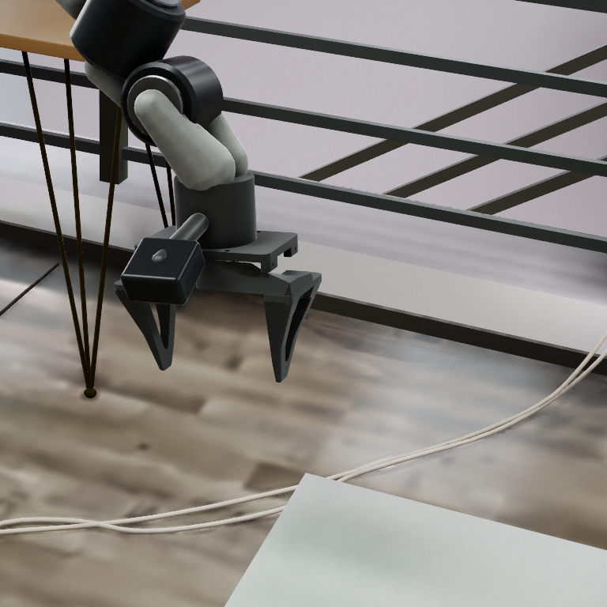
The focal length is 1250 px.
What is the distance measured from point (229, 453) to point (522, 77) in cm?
104.1

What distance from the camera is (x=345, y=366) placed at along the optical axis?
2.756 metres

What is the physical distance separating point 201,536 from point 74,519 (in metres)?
0.226

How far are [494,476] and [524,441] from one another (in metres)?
0.153

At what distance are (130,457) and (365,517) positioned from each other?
1409mm

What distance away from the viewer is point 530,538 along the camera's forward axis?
40.70 inches

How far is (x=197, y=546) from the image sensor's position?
2.171 m

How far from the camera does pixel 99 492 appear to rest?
2.288 metres

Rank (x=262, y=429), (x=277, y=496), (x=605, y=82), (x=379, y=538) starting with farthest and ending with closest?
(x=605, y=82) → (x=262, y=429) → (x=277, y=496) → (x=379, y=538)

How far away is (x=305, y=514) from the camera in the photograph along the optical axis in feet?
3.417

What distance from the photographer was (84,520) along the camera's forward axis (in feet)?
7.217

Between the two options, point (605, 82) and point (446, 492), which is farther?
point (605, 82)

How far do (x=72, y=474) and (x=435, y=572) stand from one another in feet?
4.764

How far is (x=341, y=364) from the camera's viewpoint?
2761 millimetres

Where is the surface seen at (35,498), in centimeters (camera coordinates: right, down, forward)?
(-48.6, 35.3, 226.1)

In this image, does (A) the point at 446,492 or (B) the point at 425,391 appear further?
(B) the point at 425,391

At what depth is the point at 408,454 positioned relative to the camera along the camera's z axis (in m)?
2.454

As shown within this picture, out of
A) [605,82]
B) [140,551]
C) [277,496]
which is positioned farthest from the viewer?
[605,82]

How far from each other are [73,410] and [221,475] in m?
0.366

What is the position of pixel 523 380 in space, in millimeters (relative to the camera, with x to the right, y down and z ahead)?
(486, 170, 2754)

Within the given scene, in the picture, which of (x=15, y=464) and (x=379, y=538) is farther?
(x=15, y=464)

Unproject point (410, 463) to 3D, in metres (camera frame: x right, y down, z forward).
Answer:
(0.209, 0.313, 2.440)

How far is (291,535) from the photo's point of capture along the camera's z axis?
3.333 ft
